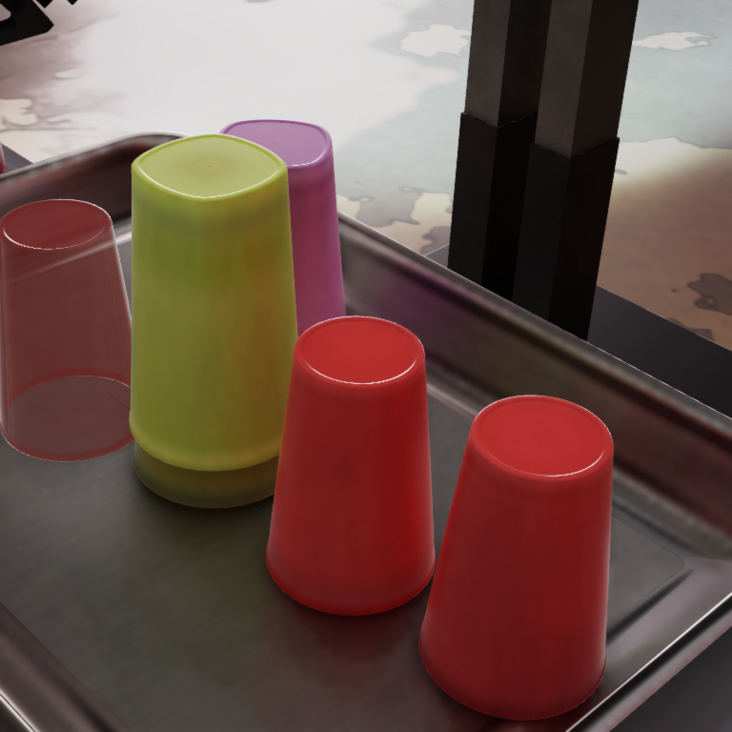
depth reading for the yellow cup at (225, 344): 551 mm.
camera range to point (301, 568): 539 mm.
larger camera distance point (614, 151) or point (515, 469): Point (614, 151).
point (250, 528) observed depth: 584 mm.
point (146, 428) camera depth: 586 mm.
